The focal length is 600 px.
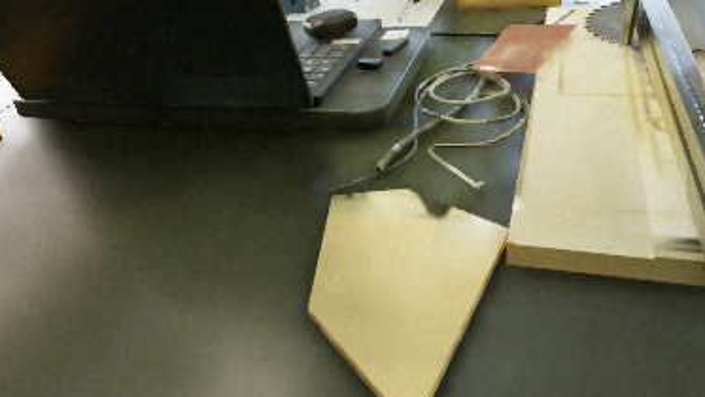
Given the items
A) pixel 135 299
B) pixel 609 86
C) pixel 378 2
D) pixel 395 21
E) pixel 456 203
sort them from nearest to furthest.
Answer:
pixel 135 299 < pixel 456 203 < pixel 609 86 < pixel 395 21 < pixel 378 2

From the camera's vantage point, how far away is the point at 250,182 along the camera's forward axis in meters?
0.506

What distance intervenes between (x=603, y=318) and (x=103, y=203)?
15.51 inches

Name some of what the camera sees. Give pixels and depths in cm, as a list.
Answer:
- reddish-brown sandpaper sheet (528, 46): 63.9 cm

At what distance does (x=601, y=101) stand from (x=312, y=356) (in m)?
0.341

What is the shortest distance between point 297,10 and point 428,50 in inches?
10.57

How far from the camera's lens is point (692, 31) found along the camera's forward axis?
2.016 ft

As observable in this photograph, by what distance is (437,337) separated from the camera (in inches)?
12.91

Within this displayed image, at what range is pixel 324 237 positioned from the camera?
0.415m

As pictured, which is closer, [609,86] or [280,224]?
[280,224]

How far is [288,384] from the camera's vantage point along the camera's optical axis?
32.0 cm

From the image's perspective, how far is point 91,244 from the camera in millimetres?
452

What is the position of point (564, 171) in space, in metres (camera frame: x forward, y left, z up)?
(0.435, -0.149, 0.019)

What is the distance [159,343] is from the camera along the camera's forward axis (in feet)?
1.167

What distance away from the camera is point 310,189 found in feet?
1.592

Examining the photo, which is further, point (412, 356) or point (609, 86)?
point (609, 86)

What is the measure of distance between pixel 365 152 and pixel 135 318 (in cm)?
24.4

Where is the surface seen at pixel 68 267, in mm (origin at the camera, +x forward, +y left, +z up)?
(430, 210, -51)
